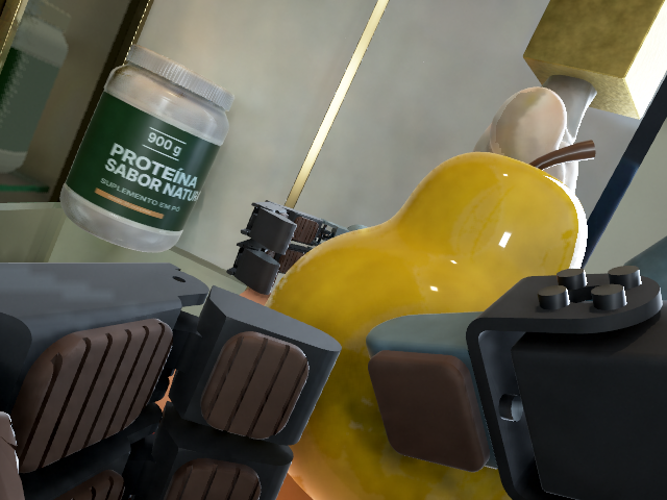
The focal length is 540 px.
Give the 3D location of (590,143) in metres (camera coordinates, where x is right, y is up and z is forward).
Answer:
(0.071, 0.030, 0.148)

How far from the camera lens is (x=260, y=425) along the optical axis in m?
0.092

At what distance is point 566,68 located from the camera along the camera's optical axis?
22.4 centimetres

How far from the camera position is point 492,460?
82 mm

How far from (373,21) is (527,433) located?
0.482 m

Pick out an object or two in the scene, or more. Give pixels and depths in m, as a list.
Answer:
- big white tub (151,194): 0.529 m

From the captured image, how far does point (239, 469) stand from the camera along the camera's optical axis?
0.313 feet

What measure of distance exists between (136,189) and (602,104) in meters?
0.419

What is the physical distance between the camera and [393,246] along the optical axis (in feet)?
0.436

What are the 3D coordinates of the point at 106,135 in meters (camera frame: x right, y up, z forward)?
(-0.217, 0.109, 0.518)

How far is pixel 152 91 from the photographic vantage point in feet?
1.662

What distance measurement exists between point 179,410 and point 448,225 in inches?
3.00

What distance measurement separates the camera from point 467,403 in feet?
0.257

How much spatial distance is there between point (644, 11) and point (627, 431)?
0.660 feet

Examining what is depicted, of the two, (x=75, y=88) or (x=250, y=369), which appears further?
(x=75, y=88)

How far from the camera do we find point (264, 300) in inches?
12.41

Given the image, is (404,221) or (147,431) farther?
(404,221)

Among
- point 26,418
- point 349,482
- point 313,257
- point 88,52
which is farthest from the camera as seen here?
point 88,52
